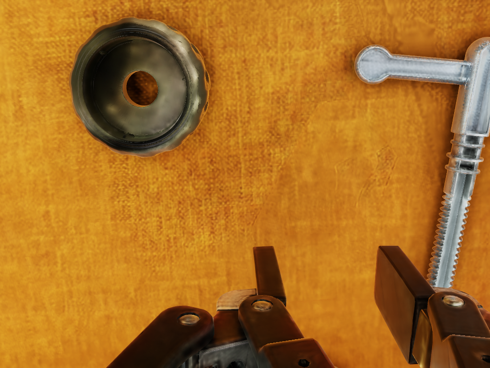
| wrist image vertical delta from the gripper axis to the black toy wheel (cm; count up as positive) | 6.6 |
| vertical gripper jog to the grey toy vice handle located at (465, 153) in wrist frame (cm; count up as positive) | 2.6 |
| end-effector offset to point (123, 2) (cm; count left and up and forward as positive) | 8.1, 9.5, 8.6 |
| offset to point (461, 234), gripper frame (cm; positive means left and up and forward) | -8.0, -1.2, 6.4 |
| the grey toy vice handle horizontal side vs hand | right |
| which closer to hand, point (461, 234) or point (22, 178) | point (461, 234) |
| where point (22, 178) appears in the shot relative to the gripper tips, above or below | above |
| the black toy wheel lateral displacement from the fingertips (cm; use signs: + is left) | 8.2 |
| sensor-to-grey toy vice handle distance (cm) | 23.5 |
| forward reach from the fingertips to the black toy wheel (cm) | 6.2 |
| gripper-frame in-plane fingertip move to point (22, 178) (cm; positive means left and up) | 13.6, 1.2 |
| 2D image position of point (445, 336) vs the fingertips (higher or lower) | lower |
